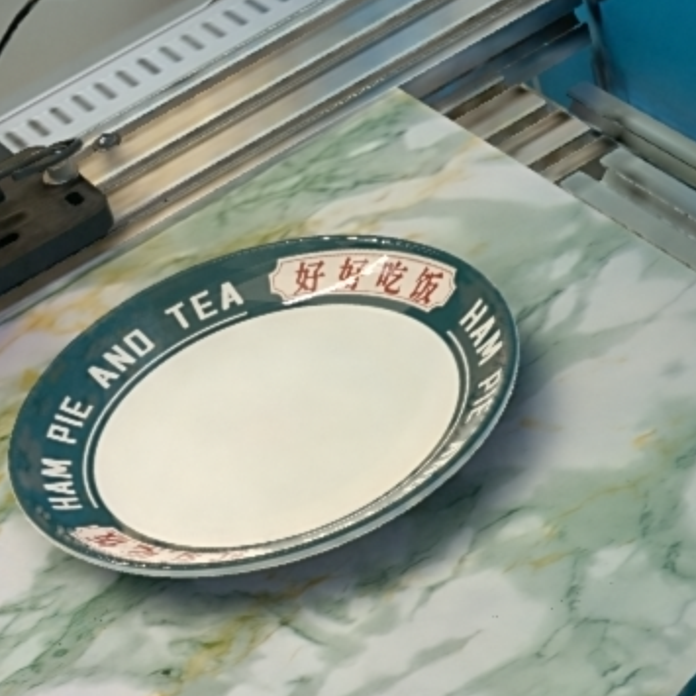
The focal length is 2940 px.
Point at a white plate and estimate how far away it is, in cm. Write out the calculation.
Position in the image: (310, 338)
Endpoints: (11, 490), (515, 322)
Size in pixels = sqrt((515 - 11)^2 + (490 - 322)^2) = 531 px
Actual size ≈ 18.2 cm
Distance from the camera = focal length * actual size / size in pixels = 2940 * 18.2 / 531 = 100.8 cm
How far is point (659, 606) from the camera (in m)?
0.904
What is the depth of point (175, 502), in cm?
100.9
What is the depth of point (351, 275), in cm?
106.4
